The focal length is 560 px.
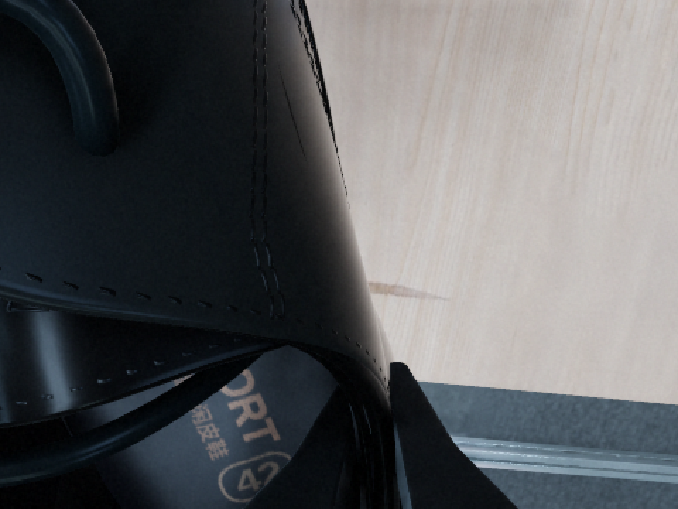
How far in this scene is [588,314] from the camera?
1.319 feet

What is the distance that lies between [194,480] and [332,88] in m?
0.271

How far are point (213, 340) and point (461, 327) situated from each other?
1.195ft

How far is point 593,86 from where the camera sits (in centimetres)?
34.7

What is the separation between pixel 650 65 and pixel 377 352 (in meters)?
0.349

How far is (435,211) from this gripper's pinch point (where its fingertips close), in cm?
27.8

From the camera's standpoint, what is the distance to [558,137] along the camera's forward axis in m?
0.359

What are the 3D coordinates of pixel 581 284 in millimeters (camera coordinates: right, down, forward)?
(175, 22, 394)

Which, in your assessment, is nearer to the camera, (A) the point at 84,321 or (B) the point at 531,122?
(A) the point at 84,321

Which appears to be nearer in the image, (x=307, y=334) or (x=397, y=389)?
(x=307, y=334)

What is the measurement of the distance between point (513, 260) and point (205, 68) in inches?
14.08

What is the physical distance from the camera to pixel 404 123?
1.185ft

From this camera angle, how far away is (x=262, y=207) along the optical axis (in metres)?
0.063

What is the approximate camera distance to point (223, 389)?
134 mm

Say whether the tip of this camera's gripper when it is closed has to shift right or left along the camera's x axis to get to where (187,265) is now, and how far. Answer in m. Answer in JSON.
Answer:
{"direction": "left", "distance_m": 0.022}

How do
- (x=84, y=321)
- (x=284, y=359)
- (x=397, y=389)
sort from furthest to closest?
1. (x=284, y=359)
2. (x=397, y=389)
3. (x=84, y=321)

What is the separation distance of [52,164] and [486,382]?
1.361ft

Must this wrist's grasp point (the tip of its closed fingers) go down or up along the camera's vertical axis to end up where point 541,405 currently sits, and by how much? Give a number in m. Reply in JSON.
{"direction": "down", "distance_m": 0.316}

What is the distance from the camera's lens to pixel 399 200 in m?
0.379

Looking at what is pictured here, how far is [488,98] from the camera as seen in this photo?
0.353 m

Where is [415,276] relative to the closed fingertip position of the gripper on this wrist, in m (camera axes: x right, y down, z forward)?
(0.048, -0.012, 0.283)

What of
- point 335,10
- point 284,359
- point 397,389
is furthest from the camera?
point 335,10

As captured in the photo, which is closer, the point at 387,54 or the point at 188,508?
the point at 188,508

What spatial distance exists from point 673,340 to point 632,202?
11.6 centimetres

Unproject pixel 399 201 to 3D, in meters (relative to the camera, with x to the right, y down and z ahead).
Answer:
(0.041, -0.036, 0.379)

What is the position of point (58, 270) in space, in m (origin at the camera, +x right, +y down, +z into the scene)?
(-0.024, 0.001, 0.049)

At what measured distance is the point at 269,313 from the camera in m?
0.061
